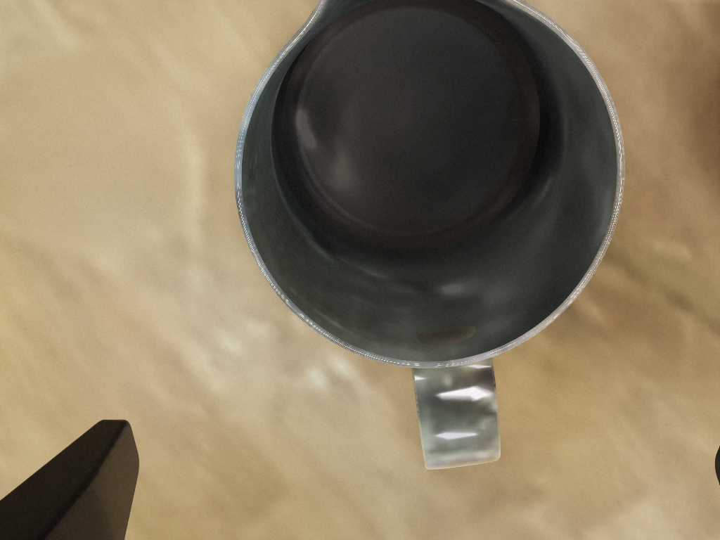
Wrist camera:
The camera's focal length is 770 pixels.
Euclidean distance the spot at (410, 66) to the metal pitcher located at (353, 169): 32 millimeters.
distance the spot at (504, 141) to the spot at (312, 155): 54 millimeters.
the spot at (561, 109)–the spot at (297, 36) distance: 76 millimeters.
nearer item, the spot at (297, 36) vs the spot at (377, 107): The spot at (297, 36).
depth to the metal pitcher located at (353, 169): 219 millimeters.
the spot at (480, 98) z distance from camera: 212 millimeters.
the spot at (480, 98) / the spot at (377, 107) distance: 29 millimeters.
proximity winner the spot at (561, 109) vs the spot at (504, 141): The spot at (561, 109).
